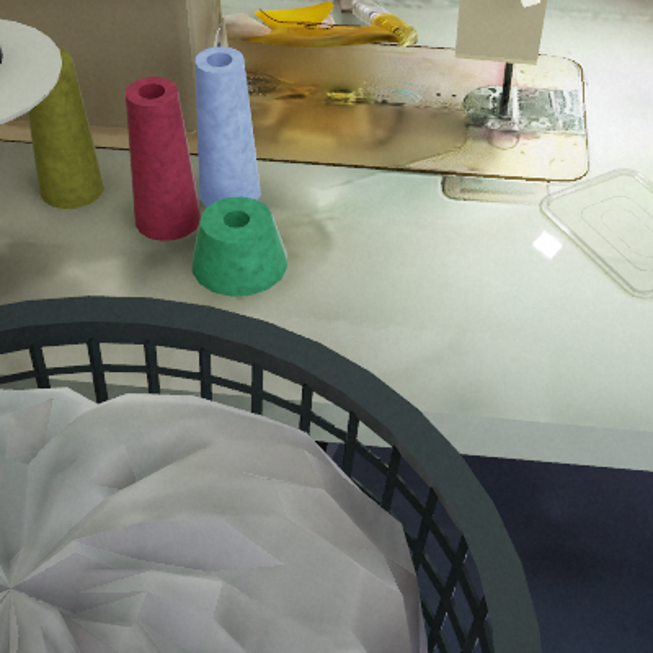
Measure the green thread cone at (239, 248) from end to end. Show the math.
Physical size ≈ 6.8 cm
Endpoints: (239, 197), (239, 295)
Size in pixels = 295 - 197 = 98 px
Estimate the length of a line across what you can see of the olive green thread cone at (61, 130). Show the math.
Physical size ≈ 4.2 cm
Endpoints: (31, 138), (89, 123)
Size in pixels = √((89 - 31)² + (138 - 123)²) = 60 px
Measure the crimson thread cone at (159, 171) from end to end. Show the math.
Physical size ≈ 11.6 cm
Endpoints: (144, 78), (171, 239)
Size in pixels = √((171 - 144)² + (239 - 78)²) = 163 px
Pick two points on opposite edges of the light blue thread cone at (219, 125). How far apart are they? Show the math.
Physical size ≈ 3.8 cm
Endpoints: (197, 128), (251, 122)
Size in pixels = √((251 - 197)² + (128 - 122)²) = 54 px
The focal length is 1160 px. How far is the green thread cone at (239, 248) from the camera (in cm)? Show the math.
Distance = focal length · physical size / size in pixels = 1160 · 6.8 / 98 = 80.5 cm
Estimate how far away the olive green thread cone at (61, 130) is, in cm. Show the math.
Distance = focal length · physical size / size in pixels = 1160 · 4.2 / 60 = 81.2 cm
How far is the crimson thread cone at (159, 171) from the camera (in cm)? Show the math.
Distance = focal length · physical size / size in pixels = 1160 · 11.6 / 163 = 82.6 cm
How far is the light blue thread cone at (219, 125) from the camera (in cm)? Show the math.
Distance = focal length · physical size / size in pixels = 1160 · 3.8 / 54 = 81.6 cm
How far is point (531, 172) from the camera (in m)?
0.891
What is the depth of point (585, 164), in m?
0.899
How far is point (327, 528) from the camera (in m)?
0.517
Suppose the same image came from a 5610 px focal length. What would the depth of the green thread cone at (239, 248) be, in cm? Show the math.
Distance = focal length · physical size / size in pixels = 5610 · 6.8 / 98 = 389.3 cm
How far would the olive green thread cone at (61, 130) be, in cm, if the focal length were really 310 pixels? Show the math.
Distance = focal length · physical size / size in pixels = 310 · 4.2 / 60 = 21.7 cm
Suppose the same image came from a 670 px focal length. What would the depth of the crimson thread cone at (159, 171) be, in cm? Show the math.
Distance = focal length · physical size / size in pixels = 670 · 11.6 / 163 = 47.7 cm
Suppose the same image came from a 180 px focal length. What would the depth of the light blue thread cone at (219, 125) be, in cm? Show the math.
Distance = focal length · physical size / size in pixels = 180 · 3.8 / 54 = 12.7 cm
